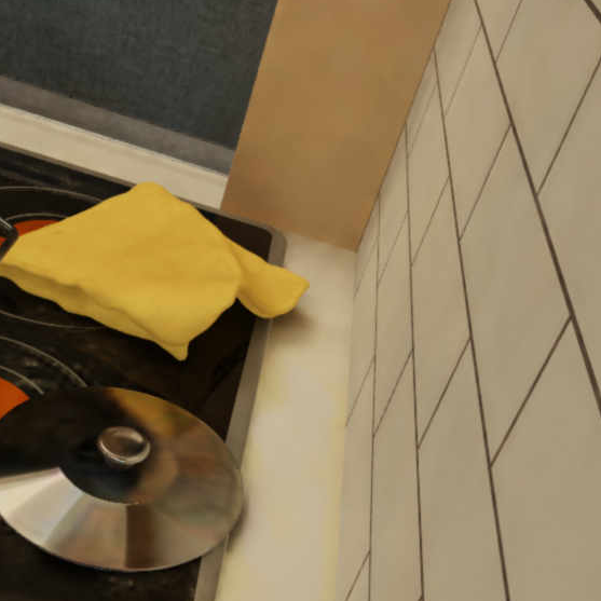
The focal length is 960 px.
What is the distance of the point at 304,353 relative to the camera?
404 millimetres

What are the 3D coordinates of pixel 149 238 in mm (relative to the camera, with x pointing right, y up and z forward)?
(-63, 25, 403)

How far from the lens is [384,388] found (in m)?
0.316

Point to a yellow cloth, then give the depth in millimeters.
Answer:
(175,262), 388 millimeters

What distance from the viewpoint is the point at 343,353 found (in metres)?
0.413

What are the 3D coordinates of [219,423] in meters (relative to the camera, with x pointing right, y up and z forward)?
(-0.029, -0.044, 0.343)

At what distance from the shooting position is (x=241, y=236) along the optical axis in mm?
465

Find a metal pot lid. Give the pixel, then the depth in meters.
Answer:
[178, 502], 0.299 meters

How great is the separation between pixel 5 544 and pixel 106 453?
0.131ft

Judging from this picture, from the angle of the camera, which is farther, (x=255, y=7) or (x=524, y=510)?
(x=255, y=7)

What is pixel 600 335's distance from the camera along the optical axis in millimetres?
153

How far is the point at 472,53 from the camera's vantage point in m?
0.341

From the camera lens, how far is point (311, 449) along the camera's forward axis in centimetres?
35.2

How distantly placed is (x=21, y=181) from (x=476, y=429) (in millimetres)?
305

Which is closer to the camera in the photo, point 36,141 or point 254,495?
point 254,495

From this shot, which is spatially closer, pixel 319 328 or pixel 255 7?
pixel 319 328

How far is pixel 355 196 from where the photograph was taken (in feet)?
1.576

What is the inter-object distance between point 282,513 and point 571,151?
171mm

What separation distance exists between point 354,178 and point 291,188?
1.25 inches
